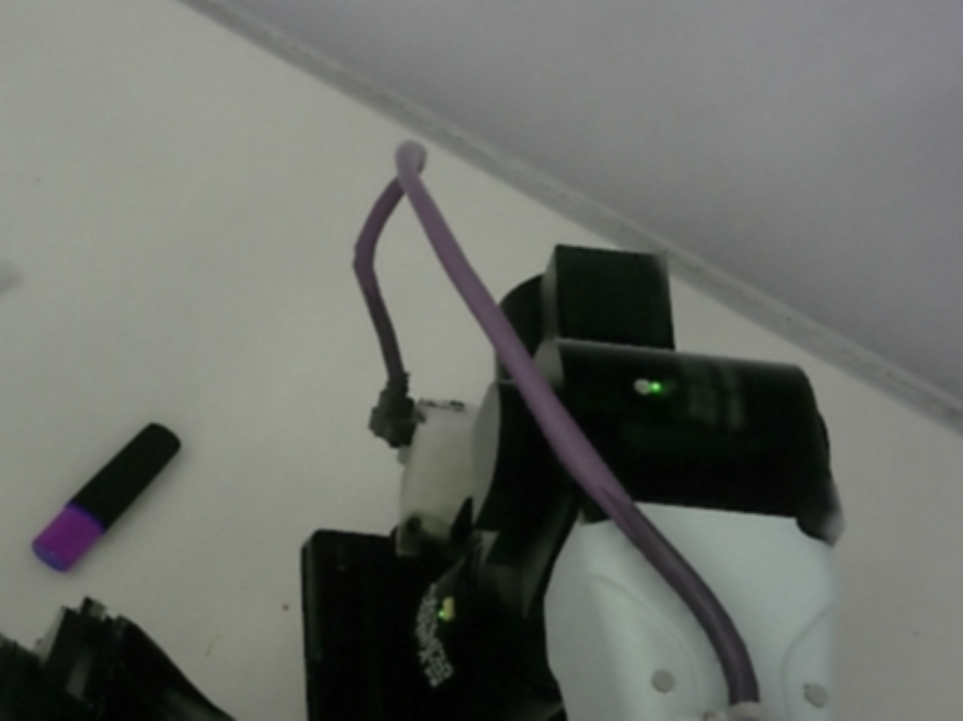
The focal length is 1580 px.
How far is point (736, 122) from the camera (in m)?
0.99
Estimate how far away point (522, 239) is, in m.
1.06
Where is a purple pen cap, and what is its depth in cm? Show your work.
Location: (68, 530)
Edge pixels: (43, 562), (88, 517)
Apparent size = √((88 - 43)² + (562 - 517)²) = 64 px
Physical size ≈ 3.3 cm
Depth = focal length · physical size / apparent size = 1580 · 3.3 / 64 = 81.5 cm
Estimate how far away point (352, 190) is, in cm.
106.7
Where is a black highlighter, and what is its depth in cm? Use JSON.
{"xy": [138, 471], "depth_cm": 88.6}
